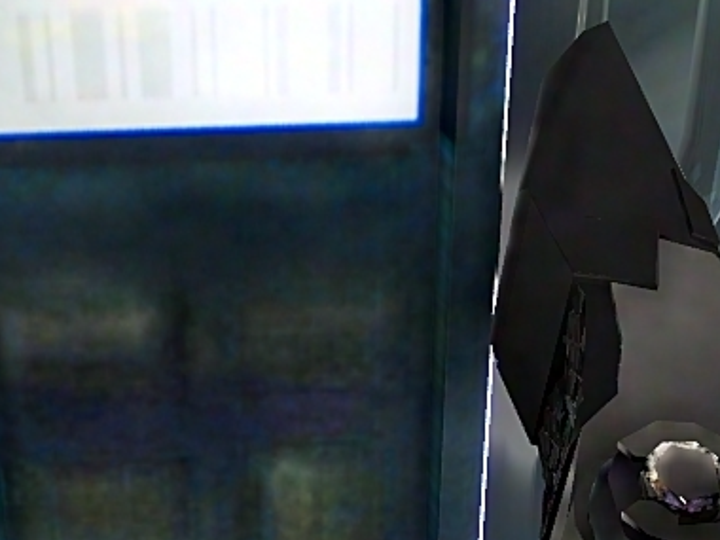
How far away does the point at (317, 209) sit from the point where this was shot? 12.7 cm from the camera.
Let me know the depth of the point at (63, 480). I'd say 13.8 cm.
At what distance from the camera does the point at (393, 338) appear? The point at (393, 338) sits about 13.4 cm away.
Judging by depth only, is the point at (637, 408) nearer to the viewer than the point at (298, 470)? Yes.
what is distance of the point at (631, 86) to the camera The point at (631, 86) sits about 12.1 cm away.
How far back from the lens is the point at (529, 222)? Roughly 11.4 cm.
what is distance between the point at (529, 222) and the point at (637, 408) Roughly 2.0 cm.
